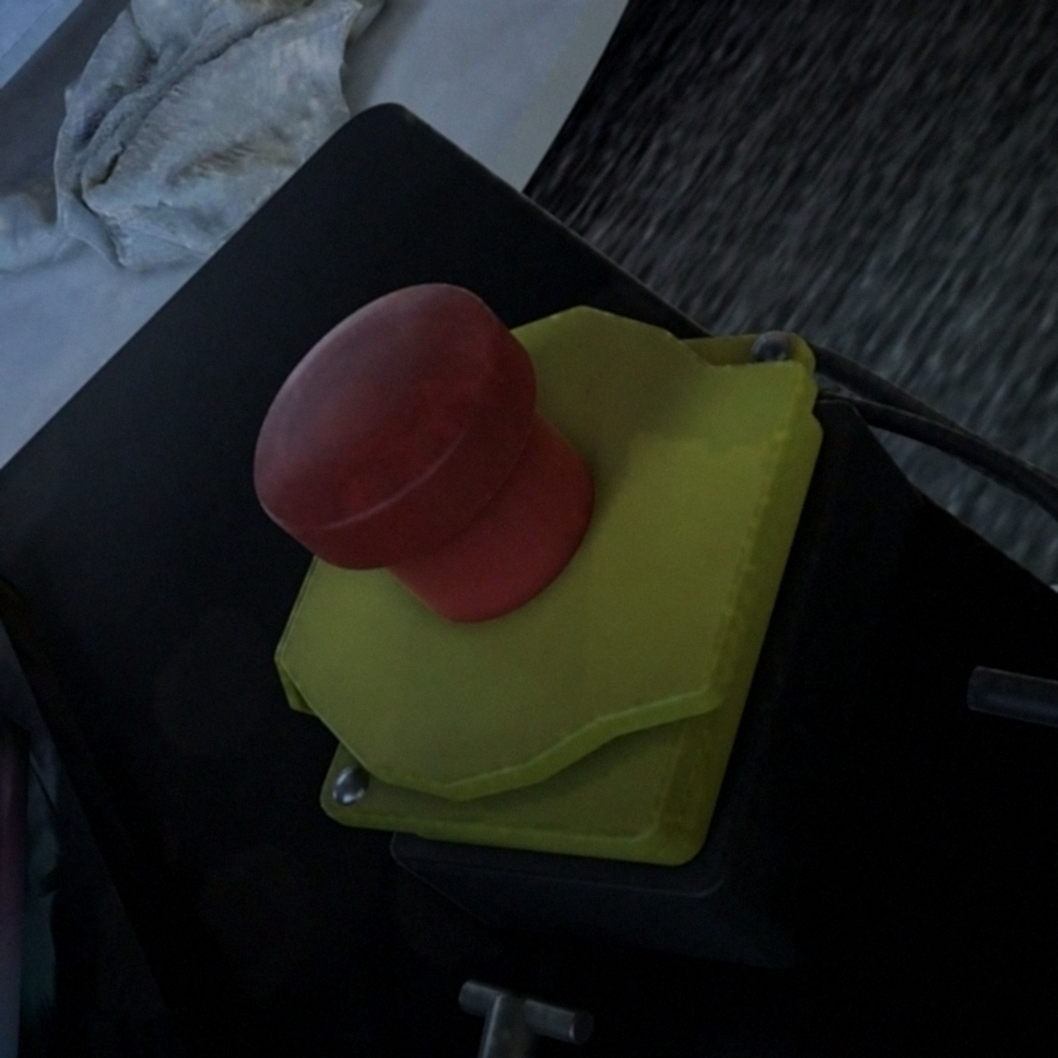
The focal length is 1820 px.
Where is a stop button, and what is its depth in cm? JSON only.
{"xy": [692, 693], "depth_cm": 21.8}
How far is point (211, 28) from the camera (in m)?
0.737
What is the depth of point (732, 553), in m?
0.227
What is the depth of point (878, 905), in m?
0.252
